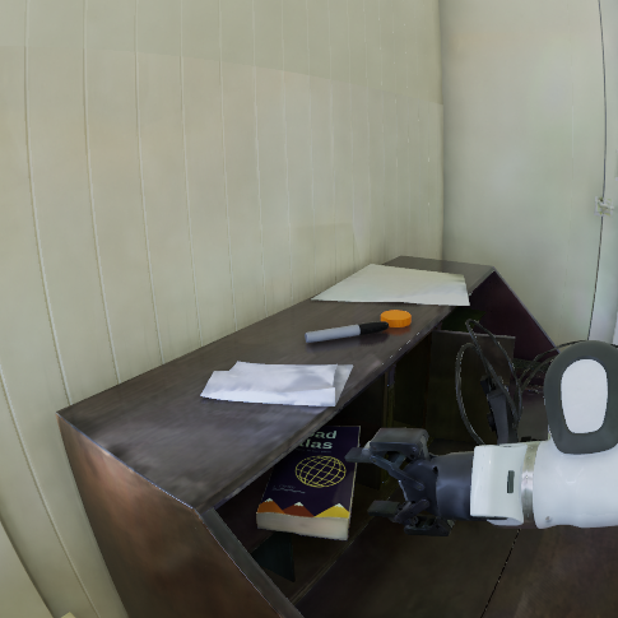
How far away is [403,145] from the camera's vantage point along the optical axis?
4.197 feet

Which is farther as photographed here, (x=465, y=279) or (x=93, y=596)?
(x=465, y=279)

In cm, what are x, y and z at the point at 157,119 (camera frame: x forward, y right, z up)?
(61.6, -21.6, 26.5)

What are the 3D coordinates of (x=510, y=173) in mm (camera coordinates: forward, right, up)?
(1457, 673, 442)

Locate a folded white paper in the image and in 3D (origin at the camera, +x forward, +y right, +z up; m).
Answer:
(307, 380), at (0.613, -0.002, -0.092)

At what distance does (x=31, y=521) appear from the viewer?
0.539m

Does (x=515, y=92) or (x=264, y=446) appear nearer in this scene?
(x=264, y=446)

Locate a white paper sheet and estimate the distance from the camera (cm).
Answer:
(404, 280), 105.1 cm

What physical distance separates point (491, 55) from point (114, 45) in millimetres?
1297

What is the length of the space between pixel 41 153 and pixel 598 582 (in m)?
0.916

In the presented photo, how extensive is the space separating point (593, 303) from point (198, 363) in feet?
4.404

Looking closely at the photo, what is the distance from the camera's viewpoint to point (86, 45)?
49.5 cm

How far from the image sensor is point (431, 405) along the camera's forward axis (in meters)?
0.883

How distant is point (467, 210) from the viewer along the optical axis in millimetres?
1580

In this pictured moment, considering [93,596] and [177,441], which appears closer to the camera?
[177,441]

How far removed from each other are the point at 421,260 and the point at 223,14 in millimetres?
803

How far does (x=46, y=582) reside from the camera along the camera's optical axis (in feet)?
1.836

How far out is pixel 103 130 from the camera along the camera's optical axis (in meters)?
0.551

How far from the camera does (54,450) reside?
22.22 inches
